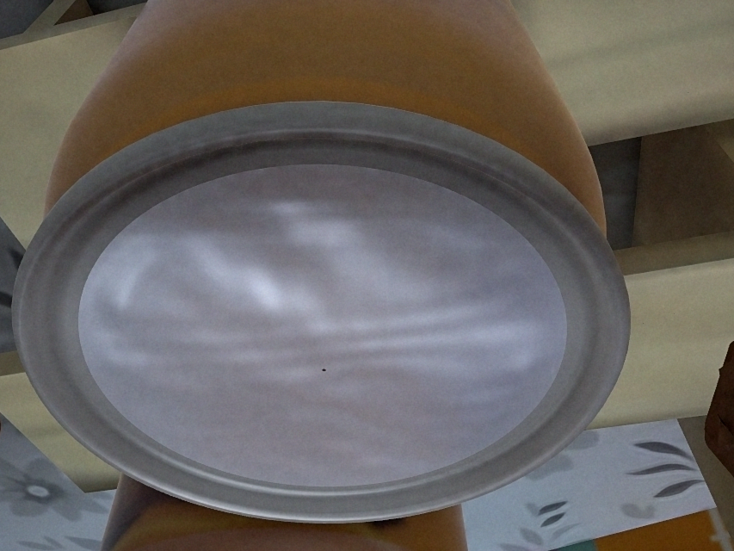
[request] Is it more than 10 centimetres from the camera to the round container @ (463, 303)?
1: No
2: Yes
[reply] 1
[request] How far apart, point to point, are pixel (147, 27) and the round container @ (463, 303)?
1: 2 centimetres
2: 4 centimetres
3: 1 centimetre
[reply] 2
[request] Along the viewing direction, how far away is pixel (138, 108)?
1: 5 centimetres
2: 3 centimetres
[reply] 1
[request] Of pixel (589, 96) and pixel (428, 422), which sits deeper in the scene?
1: pixel (428, 422)
2: pixel (589, 96)
[reply] 2
[request] Which is closest to the camera between pixel (624, 267) and pixel (496, 281)?
1: pixel (496, 281)
2: pixel (624, 267)
[reply] 1
[request] At what distance from the camera does pixel (147, 27) appear?
1: 6 centimetres
2: 26 centimetres
3: 13 centimetres
[reply] 1
